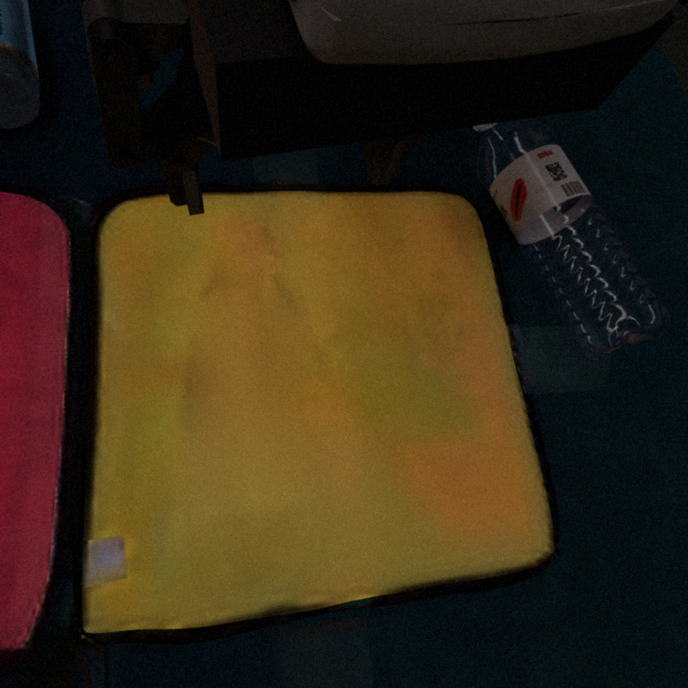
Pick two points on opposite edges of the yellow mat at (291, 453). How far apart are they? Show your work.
Physical span ~ 29.1 cm
Endpoints: (242, 185), (322, 614)
Span in pixels = sqrt((322 - 242)**2 + (614 - 185)**2) = 436 px
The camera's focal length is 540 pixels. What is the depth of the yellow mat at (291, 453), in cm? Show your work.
Depth = focal length * physical span / span in pixels = 540 * 29.1 / 436 = 36.0 cm
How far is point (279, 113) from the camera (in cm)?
9.9
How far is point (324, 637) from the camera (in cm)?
30.3
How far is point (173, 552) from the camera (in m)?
0.303
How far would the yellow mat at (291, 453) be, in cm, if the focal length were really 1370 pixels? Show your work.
Depth = focal length * physical span / span in pixels = 1370 * 29.1 / 436 = 91.4 cm
